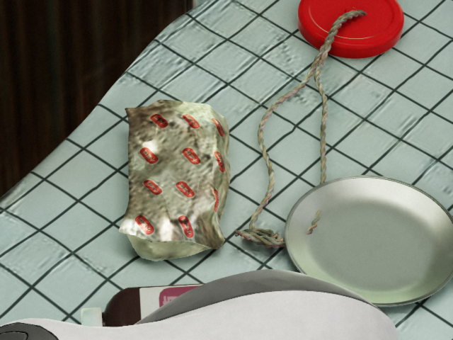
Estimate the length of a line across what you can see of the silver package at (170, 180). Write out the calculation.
Actual size: about 8.0 cm
Edges: (128, 179), (229, 183)
Size in pixels = sqrt((229 - 128)^2 + (183 - 179)^2) = 101 px
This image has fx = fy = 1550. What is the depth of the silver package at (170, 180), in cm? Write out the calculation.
Depth = focal length * actual size / size in pixels = 1550 * 8.0 / 101 = 122.8 cm
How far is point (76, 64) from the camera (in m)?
1.361
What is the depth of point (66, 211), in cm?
118.9
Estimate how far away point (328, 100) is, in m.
1.294
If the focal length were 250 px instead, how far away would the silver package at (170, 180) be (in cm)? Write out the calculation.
Depth = focal length * actual size / size in pixels = 250 * 8.0 / 101 = 19.8 cm
